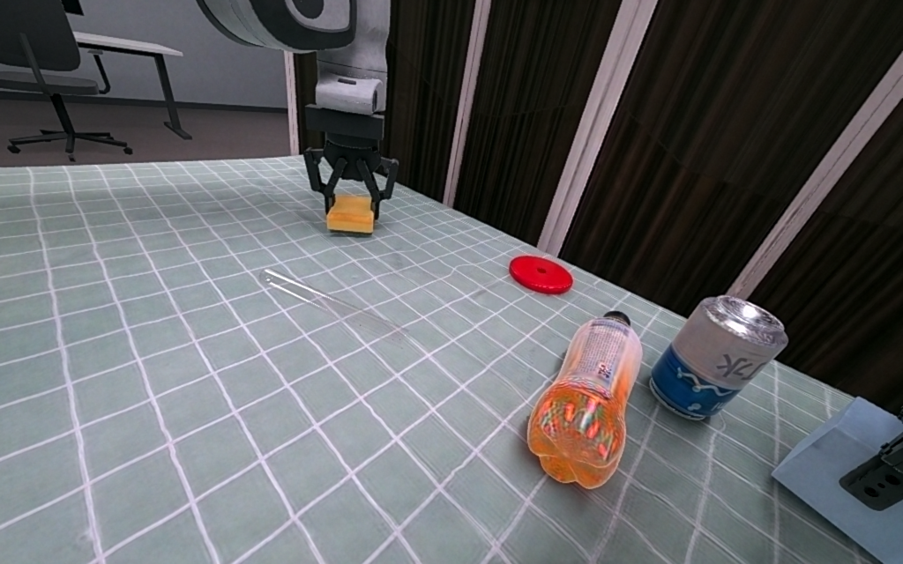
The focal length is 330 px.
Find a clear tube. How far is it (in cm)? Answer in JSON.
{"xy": [273, 280], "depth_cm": 36.2}
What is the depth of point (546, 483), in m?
0.24
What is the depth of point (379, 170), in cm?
100.5
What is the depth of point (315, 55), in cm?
78.7
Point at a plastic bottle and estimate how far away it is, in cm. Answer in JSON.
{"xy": [583, 418], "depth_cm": 22.2}
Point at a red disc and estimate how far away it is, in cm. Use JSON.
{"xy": [542, 270], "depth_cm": 50.6}
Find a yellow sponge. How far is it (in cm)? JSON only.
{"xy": [354, 208], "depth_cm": 52.6}
